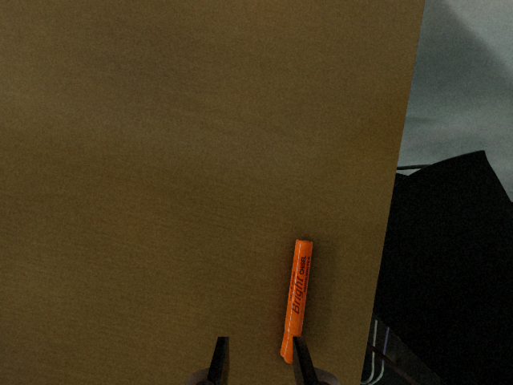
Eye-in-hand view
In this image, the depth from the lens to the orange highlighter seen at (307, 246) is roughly 23.0 centimetres.
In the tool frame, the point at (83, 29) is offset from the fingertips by 21.2 centimetres left, 30.6 centimetres up and 11.2 centimetres forward.
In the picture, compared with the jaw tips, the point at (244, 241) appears higher.
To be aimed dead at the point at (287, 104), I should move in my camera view up.
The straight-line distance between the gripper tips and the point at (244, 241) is 11.0 centimetres.
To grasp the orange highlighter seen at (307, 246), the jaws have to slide right.
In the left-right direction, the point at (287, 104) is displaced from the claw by 3.4 centimetres right.
